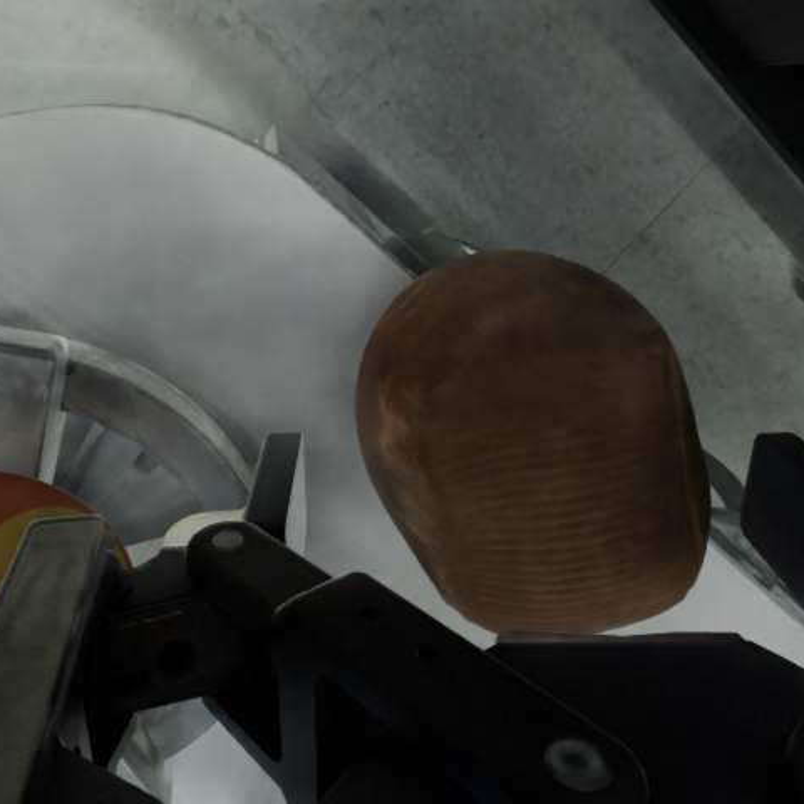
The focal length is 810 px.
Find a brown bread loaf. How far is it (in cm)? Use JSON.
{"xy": [530, 412], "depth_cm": 13.9}
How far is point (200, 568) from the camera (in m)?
0.109
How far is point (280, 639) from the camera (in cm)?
9.5
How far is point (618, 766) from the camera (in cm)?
7.0
